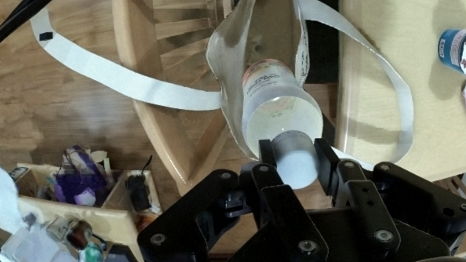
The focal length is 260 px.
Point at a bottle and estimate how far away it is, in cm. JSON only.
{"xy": [274, 103], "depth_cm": 18.3}
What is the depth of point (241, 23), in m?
0.428
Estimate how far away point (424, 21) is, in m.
0.364
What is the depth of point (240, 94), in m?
0.473
